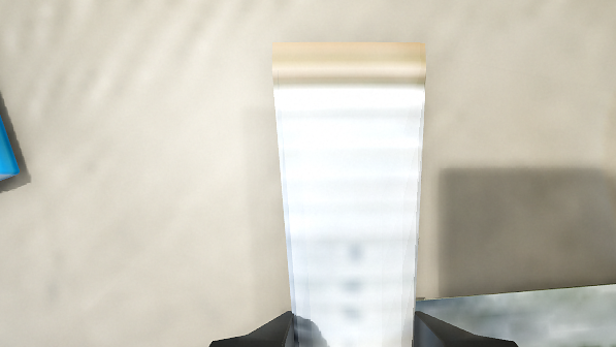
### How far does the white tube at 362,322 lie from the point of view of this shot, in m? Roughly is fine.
0.12 m.

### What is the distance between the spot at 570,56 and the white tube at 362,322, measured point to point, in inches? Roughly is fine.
4 in.

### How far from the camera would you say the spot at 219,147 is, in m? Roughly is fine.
0.16 m.

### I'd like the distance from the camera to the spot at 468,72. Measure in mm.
157 mm.

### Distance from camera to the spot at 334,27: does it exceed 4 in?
Yes.

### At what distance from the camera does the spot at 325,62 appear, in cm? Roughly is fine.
12 cm.

